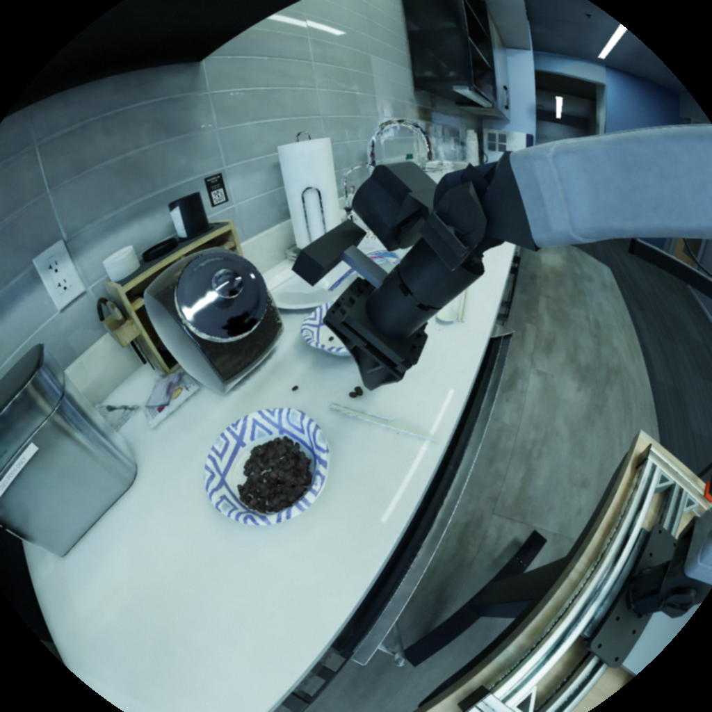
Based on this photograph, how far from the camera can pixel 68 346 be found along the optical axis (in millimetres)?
371

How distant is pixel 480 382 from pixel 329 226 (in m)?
0.525

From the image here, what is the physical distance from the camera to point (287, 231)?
78.0 cm

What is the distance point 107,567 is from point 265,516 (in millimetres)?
266

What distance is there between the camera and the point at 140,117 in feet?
1.071

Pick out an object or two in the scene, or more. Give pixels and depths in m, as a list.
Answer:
- metal bin (67,482): 0.218 m
- pale plastic knife (373,420): 0.366 m
- black holder (192,220): 0.450 m
- bowl (218,480): 0.292 m

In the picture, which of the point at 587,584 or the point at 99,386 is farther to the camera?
the point at 99,386

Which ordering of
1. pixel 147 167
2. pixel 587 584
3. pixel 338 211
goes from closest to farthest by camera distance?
pixel 587 584
pixel 147 167
pixel 338 211

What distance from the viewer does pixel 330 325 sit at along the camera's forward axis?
29.0cm

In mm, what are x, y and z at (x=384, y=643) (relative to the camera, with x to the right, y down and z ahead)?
(96, 978, 651)

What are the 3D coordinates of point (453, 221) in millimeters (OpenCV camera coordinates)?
(59, -81, 156)

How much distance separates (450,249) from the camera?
6.69 inches

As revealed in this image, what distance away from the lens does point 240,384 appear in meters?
0.443

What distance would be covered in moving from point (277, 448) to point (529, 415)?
136.4 centimetres

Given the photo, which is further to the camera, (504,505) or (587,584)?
(504,505)

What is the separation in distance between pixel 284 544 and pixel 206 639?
14.8 cm

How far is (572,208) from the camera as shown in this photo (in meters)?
0.104

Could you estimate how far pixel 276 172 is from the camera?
2.251ft
